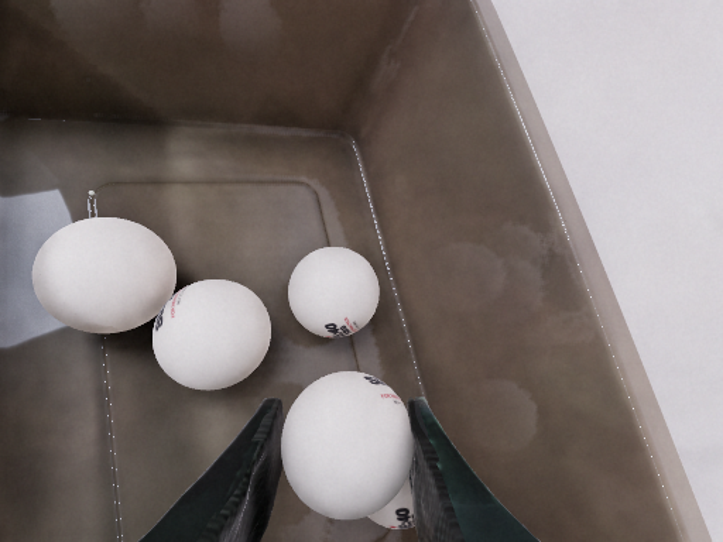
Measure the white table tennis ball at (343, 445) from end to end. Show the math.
True size ≈ 3.7 cm
Edge pixels: (281, 445), (413, 445)
Apparent size = 413 - 281 = 132 px
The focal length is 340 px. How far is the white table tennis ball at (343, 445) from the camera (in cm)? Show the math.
Distance from the camera = focal length * true size / apparent size = 340 * 3.7 / 132 = 9.5 cm
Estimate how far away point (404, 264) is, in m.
0.184
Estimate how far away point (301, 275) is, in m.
0.139
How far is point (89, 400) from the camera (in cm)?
12.4
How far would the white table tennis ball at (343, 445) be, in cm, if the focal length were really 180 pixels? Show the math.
Distance from the camera = focal length * true size / apparent size = 180 * 3.7 / 132 = 5.0 cm
